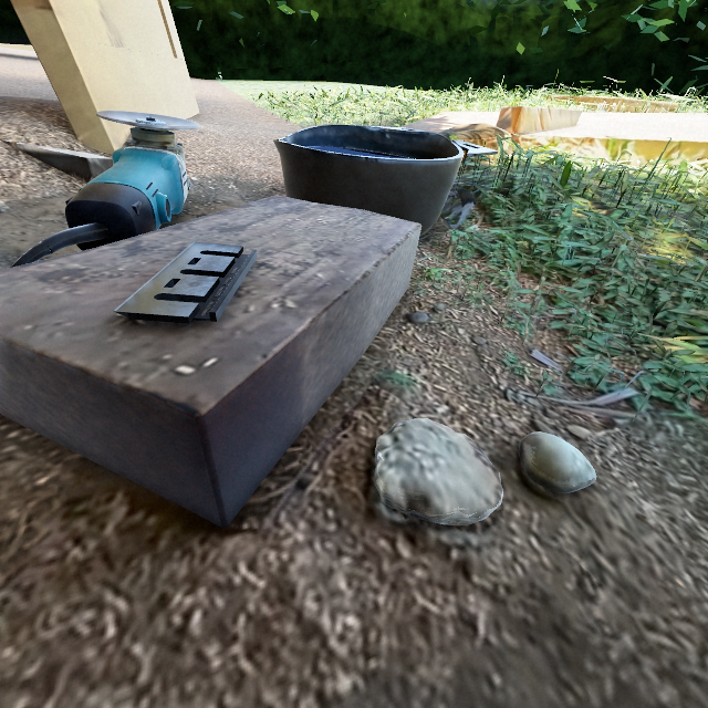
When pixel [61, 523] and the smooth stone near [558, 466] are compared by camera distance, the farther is the smooth stone near [558, 466].
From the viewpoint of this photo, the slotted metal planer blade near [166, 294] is 14.6 cm away.
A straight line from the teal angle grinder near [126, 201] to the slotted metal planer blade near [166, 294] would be 18.3 cm long.
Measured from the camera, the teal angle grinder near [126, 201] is 26.9 cm away.
